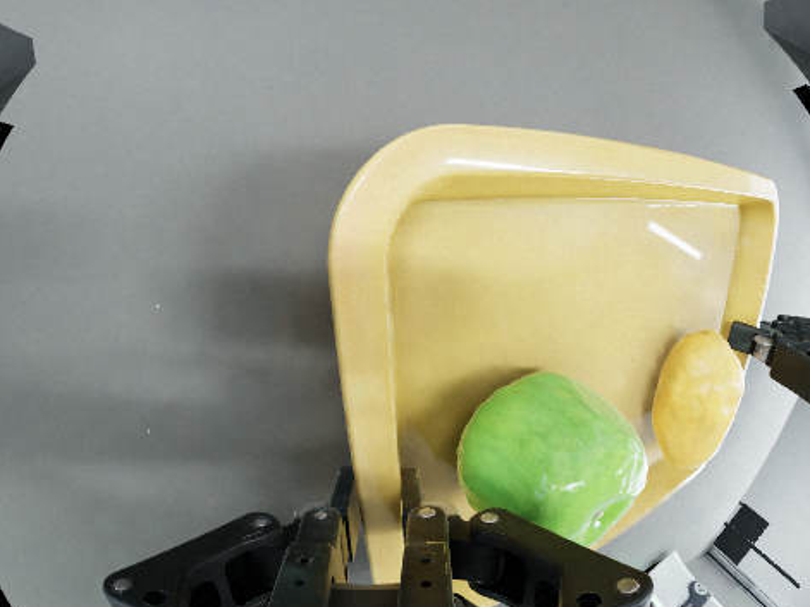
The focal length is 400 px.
From the fingertips, how far forward (along the gripper axis) is the yellow potato at (693, 384)?

~3.0cm

Homework: in the wrist camera image, how far above or below the gripper axis is the yellow potato at (693, 384)?

Up by 3.2cm

Say whether the arm needs to shift left or right to align with the yellow potato at (693, 384).

Right

